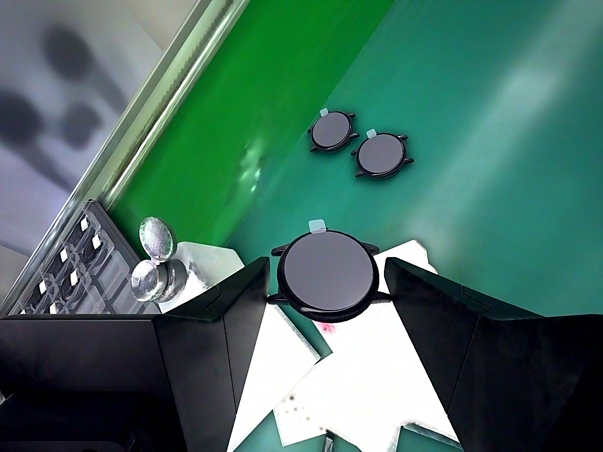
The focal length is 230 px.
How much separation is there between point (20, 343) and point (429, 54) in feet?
1.06

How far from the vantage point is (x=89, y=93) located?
0.33m

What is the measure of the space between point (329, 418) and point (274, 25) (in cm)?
48.1

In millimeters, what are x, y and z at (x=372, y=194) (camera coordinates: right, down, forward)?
(69, -31, 227)

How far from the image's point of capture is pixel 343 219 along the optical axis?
23.3 cm

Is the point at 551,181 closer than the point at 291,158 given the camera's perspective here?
Yes

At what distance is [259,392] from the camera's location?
0.22 metres

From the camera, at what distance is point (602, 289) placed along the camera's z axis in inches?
6.14

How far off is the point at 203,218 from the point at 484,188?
31.0 cm

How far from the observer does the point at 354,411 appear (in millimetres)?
194

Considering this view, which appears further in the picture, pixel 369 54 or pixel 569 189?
pixel 369 54

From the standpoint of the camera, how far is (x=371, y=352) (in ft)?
0.64

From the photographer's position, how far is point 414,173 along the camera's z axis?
0.22m

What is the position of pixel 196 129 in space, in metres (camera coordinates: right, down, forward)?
(-0.160, -0.147, 0.358)

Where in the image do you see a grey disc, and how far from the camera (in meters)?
(317, 274), 0.101 meters

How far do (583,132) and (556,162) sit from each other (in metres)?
0.03

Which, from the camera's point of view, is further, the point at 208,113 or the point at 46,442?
the point at 208,113

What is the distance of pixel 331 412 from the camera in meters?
0.20
